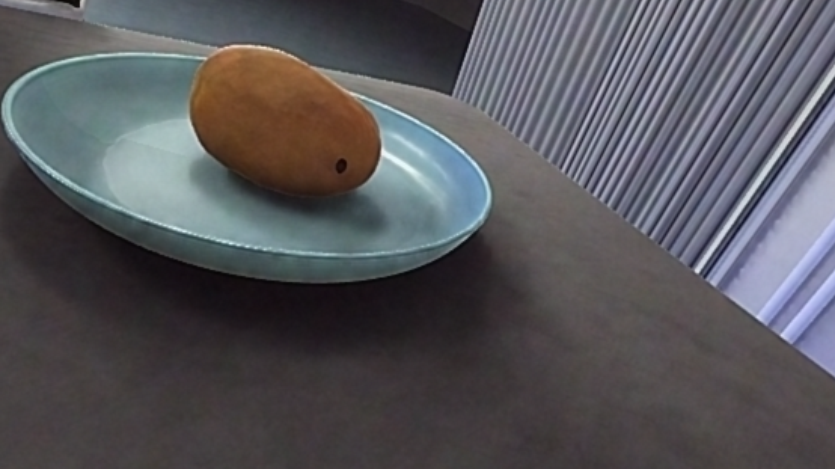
The span of the potato along its longest direction is 9 centimeters.
A grasp on the potato requires a jaw opening of about 5 centimeters.
The potato sits 19 centimeters from the camera.
